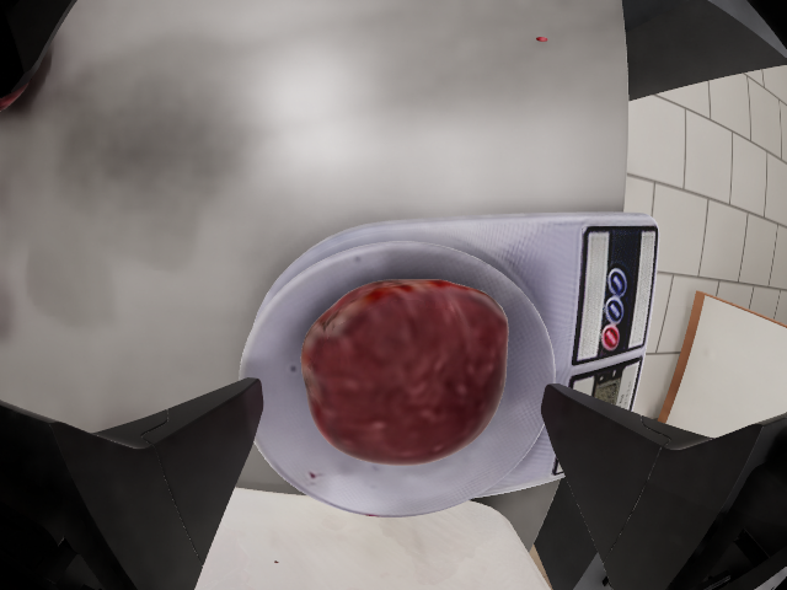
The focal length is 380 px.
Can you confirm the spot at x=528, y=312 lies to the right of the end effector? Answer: Yep
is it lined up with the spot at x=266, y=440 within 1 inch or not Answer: Nope
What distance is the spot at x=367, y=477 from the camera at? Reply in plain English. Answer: In this image, the depth of the spot at x=367, y=477 is roughly 6.4 inches.
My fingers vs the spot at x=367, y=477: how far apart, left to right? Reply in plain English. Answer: The left/right gap between the gripper fingers and the spot at x=367, y=477 measures 0.6 inches to the left.
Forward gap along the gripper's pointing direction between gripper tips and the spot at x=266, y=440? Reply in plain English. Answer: Along the gripper's pointing direction, the spot at x=266, y=440 lies ahead of the fingertips by 1.5 inches.
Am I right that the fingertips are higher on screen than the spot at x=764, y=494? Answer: Yep.
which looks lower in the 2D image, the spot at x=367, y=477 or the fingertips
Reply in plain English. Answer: The spot at x=367, y=477 is lower in the 2D image.
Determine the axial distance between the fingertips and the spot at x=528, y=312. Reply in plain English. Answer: To be level with the spot at x=528, y=312, the gripper must still advance 1.6 inches.
